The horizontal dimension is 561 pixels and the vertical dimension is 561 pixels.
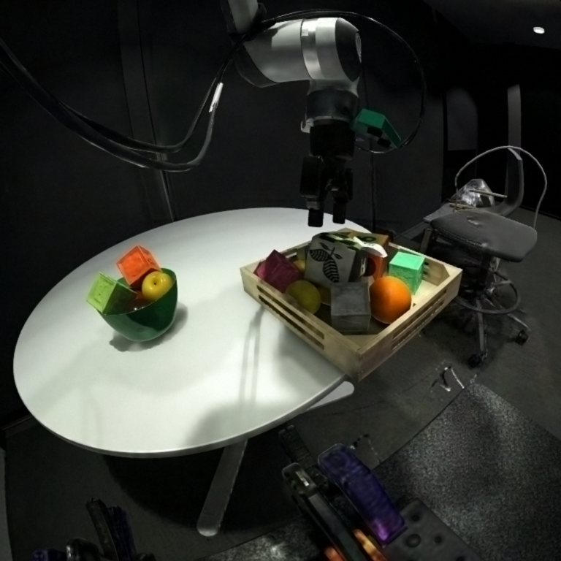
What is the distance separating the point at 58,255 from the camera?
94.1 cm

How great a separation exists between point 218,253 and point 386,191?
1886 mm

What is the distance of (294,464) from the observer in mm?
160

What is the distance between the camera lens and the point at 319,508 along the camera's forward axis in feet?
0.425

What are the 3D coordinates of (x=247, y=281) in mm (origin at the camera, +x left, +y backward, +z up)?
(61, -516, -2)

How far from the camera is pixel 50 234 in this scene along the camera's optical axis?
891 mm

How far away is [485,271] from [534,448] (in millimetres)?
1350

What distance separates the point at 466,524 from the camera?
118mm

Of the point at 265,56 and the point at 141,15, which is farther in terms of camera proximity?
the point at 141,15

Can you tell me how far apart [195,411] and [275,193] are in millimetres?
1343

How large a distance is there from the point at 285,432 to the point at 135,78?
1.307 meters

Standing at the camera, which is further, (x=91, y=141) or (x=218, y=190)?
(x=218, y=190)

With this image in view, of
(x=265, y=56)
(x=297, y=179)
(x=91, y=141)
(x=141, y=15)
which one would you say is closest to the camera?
(x=91, y=141)

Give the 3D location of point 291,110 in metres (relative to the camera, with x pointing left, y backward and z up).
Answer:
(-0.063, -1.358, 0.939)

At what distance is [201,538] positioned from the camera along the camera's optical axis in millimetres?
628

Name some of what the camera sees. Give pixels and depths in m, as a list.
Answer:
- grey block (342, 311): 0.372 m
- swivel chair (516, 243): 0.885 m
- orange block (129, 268): 0.440 m
- olive green block (106, 299): 0.371 m
- green bowl (149, 317): 0.393 m

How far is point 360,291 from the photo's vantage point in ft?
1.262

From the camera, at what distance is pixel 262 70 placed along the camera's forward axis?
0.314m
